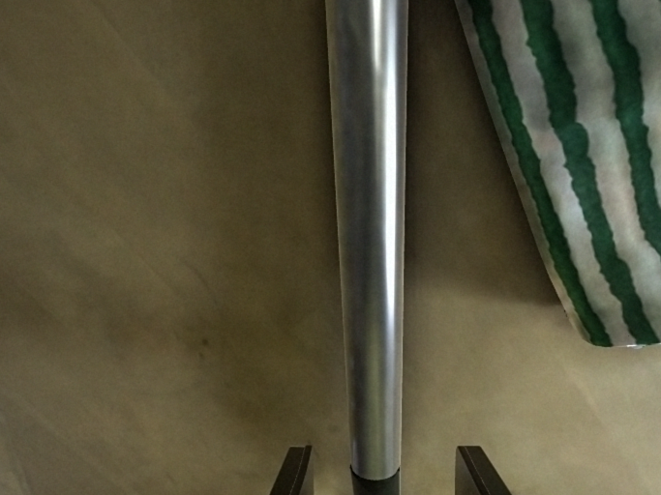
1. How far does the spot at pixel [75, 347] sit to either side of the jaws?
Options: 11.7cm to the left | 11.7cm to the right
11.7cm to the left
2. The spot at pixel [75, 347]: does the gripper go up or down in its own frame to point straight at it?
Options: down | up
up
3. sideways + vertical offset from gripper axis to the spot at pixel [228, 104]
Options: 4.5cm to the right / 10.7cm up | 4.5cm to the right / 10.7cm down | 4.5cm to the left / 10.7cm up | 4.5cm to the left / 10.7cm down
4.5cm to the left / 10.7cm up
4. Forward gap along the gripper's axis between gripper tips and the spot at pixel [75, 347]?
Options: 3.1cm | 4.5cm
4.5cm
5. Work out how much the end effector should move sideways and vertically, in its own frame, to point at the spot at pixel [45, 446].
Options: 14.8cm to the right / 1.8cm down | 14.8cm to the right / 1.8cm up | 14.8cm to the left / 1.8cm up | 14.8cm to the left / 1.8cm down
14.8cm to the left / 1.8cm down
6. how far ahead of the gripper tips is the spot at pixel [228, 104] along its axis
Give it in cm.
0.6cm
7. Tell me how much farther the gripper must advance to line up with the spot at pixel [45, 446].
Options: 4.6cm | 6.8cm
6.8cm
